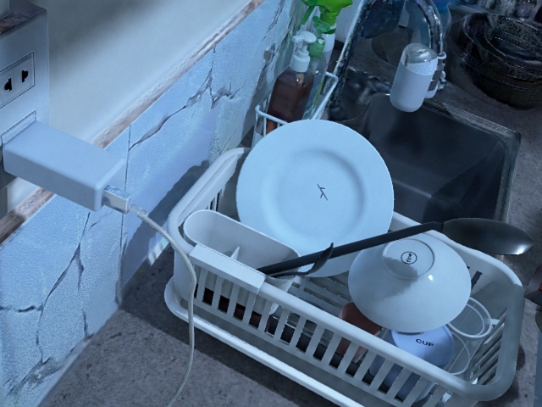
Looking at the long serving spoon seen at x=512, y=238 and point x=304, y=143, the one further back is point x=304, y=143.
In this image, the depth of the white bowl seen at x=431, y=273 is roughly 75.4 centimetres.
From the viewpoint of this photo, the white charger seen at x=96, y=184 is 42.7 centimetres away.
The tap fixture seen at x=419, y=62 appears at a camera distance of 106.3 centimetres.
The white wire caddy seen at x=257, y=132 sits 116.6 centimetres from the camera.
